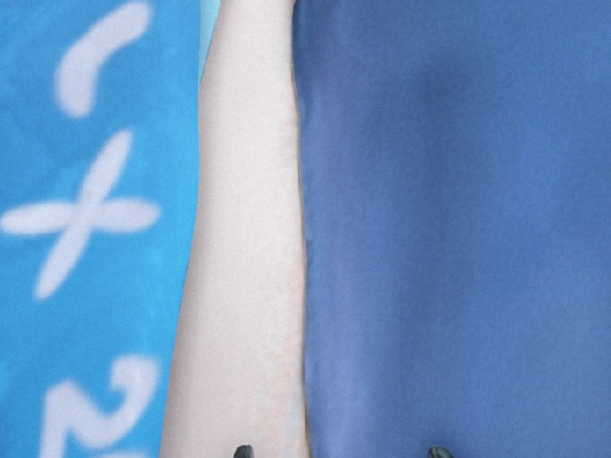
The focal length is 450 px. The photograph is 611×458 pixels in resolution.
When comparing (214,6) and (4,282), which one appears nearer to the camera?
(4,282)

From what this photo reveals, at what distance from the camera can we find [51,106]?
0.390ft

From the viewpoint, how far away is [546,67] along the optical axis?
0.486 ft

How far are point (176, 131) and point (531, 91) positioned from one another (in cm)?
11.3

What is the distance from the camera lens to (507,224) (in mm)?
138

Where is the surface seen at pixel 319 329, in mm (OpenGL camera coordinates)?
(4, -30, -134)

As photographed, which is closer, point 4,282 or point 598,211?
point 4,282

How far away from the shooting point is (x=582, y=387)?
12.7 centimetres

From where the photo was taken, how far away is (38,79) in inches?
4.62

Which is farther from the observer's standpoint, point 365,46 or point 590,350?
point 365,46

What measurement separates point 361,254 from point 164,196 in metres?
0.060

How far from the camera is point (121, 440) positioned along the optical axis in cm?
11.2

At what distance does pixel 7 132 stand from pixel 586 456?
0.177m

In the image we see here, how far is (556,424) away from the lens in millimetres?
125

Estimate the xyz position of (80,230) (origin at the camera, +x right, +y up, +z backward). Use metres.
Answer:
(-0.061, 0.000, -0.122)

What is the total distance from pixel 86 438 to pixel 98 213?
0.058 m

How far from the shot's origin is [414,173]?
0.141 m

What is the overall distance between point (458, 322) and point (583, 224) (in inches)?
1.97

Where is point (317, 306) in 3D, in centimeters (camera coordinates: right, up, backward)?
(0.4, -2.4, -13.5)

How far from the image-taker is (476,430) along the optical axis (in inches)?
4.90
